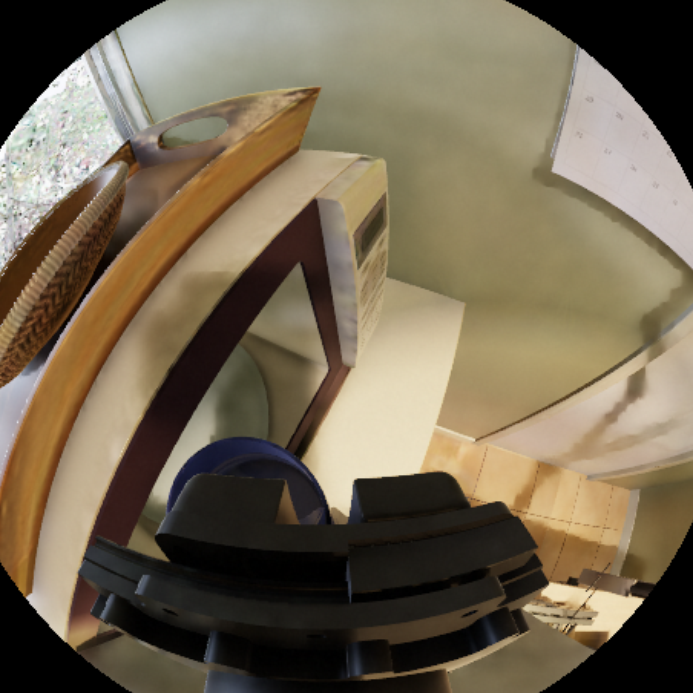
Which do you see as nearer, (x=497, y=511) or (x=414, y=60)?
(x=497, y=511)

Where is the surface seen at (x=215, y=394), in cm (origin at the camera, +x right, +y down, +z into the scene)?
(-19.1, 7.0, 35.9)

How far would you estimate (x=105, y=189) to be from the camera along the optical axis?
0.10 m

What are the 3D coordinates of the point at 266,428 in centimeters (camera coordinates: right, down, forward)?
(-10.4, 10.6, 33.1)

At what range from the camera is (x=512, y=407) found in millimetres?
753

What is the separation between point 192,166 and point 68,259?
212mm

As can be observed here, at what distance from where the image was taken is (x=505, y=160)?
23.8cm

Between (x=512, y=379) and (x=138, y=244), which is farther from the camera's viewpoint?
(x=512, y=379)

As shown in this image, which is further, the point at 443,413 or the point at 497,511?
the point at 443,413

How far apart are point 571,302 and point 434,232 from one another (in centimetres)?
27.2

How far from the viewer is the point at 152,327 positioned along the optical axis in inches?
5.04

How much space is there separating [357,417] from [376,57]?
491 millimetres

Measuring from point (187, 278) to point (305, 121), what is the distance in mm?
180

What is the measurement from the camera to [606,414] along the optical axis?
54.9cm

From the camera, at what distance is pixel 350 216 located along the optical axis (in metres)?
0.19

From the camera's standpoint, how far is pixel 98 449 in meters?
0.09

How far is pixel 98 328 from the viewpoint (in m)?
0.10
